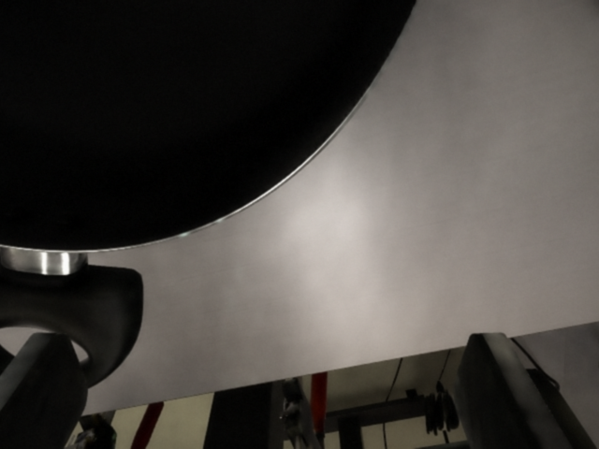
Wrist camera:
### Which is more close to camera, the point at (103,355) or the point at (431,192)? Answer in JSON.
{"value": "point at (103,355)"}

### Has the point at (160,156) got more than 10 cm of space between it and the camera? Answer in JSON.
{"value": true}

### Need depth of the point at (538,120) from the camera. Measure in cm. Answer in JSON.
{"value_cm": 23.3}

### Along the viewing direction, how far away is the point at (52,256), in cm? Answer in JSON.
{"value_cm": 16.0}

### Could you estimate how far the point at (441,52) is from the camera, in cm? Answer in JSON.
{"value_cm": 21.7}

